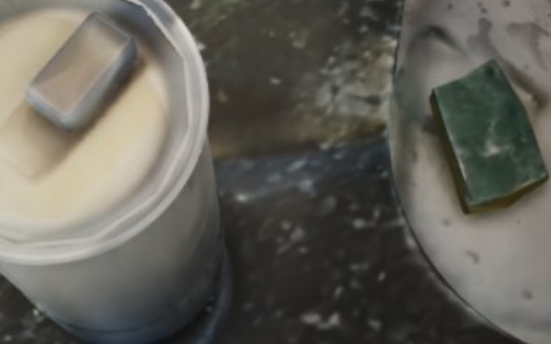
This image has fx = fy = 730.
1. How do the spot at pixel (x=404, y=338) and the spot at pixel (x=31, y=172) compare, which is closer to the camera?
the spot at pixel (x=31, y=172)
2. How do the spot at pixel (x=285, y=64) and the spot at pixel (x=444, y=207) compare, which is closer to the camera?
the spot at pixel (x=285, y=64)
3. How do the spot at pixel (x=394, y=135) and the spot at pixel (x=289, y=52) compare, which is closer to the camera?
the spot at pixel (x=289, y=52)
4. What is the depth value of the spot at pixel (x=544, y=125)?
64.4 centimeters
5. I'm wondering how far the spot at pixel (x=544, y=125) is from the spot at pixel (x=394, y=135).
13.3 centimeters
